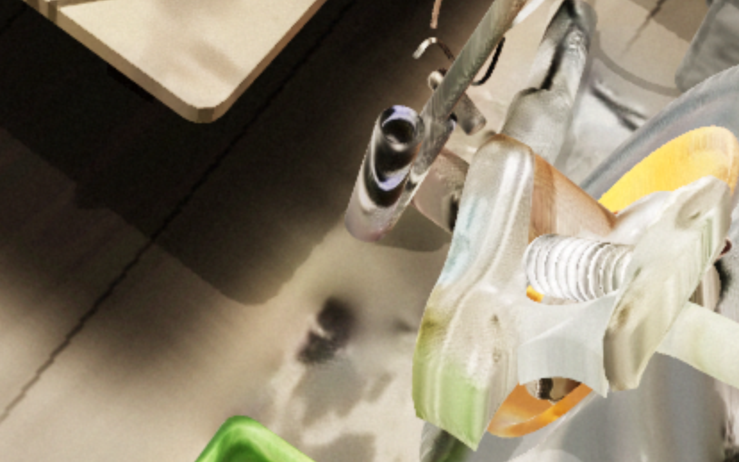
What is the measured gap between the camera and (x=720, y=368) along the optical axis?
1.136 m

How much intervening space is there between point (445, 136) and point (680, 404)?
0.352 meters

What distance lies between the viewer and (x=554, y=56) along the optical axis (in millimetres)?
1694

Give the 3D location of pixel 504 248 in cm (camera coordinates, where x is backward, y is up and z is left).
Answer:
(-138.0, -1.1, -8.3)

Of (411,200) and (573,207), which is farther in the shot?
(411,200)

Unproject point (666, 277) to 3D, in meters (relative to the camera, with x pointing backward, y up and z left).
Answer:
(-1.164, -0.024, -0.154)

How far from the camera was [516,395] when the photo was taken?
1.490 metres

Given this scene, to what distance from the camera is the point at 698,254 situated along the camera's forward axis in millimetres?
1176

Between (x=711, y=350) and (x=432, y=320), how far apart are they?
0.230 m

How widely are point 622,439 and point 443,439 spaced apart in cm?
22.9

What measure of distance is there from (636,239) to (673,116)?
0.158 meters

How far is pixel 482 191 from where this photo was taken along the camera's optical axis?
140.1 centimetres

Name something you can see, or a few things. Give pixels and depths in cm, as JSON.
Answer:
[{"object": "partly disassembled vehicle", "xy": [725, 277], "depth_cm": 126.2}]

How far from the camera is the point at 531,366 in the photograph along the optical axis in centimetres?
124.3

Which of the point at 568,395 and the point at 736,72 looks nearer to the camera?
the point at 568,395

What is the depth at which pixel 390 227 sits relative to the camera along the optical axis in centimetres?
162.2

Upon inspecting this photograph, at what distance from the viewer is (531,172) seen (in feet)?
4.607
